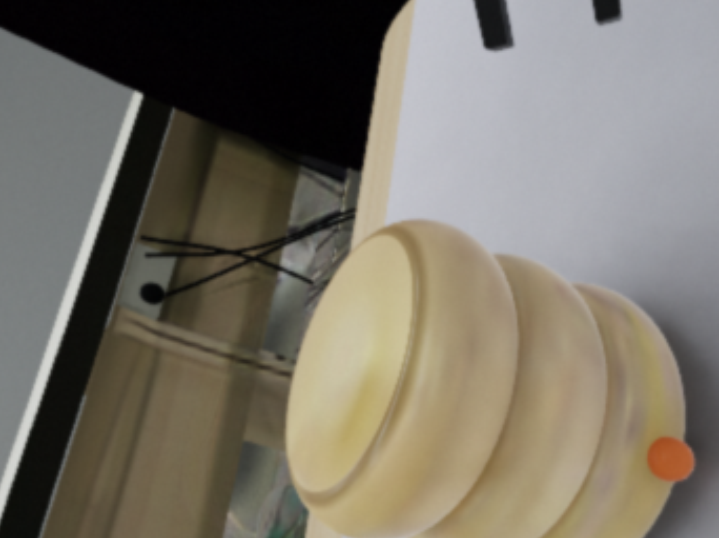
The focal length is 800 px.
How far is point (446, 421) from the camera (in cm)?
21.2
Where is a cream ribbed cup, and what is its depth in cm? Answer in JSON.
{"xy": [389, 415], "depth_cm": 21.6}
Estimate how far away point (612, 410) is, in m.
0.23
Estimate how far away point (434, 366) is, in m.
0.21
